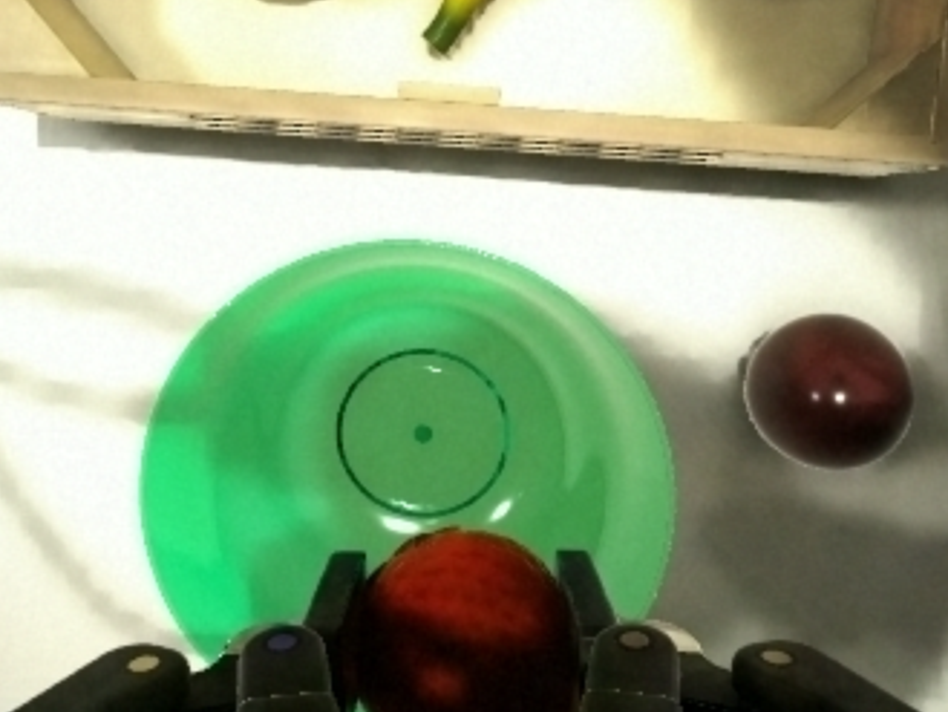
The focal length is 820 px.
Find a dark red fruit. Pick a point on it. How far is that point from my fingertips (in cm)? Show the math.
Where the fingertips would meet: pixel (459, 593), depth: about 16.8 cm
Dark red fruit: pixel (476, 701), depth: about 13.5 cm
Forward = object depth - fingertip depth = 13.5 - 16.8 = -3.3 cm
Right of the fingertips: about 0.3 cm
Down from the fingertips: about 0.8 cm
Distance = sqrt(forward^2 + right^2 + down^2) = sqrt((-3.3)^2 + 0.3^2 + 0.8^2) = 3.4 cm
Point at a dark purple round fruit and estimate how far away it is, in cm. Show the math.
Position in the image: (814, 402)
Edges: (828, 314), (828, 469)
Size in pixels = 469 - 314 = 155 px
Real size: about 5.1 cm
Depth = focal length * real size / size in pixels = 820 * 5.1 / 155 = 27.0 cm
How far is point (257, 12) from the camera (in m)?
0.291
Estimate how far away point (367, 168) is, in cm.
30.2
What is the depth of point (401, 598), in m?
0.145
